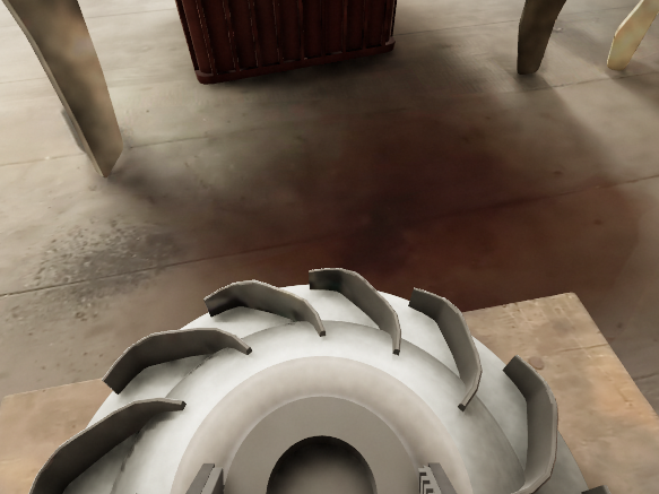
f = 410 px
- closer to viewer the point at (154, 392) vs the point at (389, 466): the point at (389, 466)
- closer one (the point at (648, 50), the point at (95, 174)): the point at (95, 174)
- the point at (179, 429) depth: 14.5 cm
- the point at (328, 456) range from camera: 14.0 cm
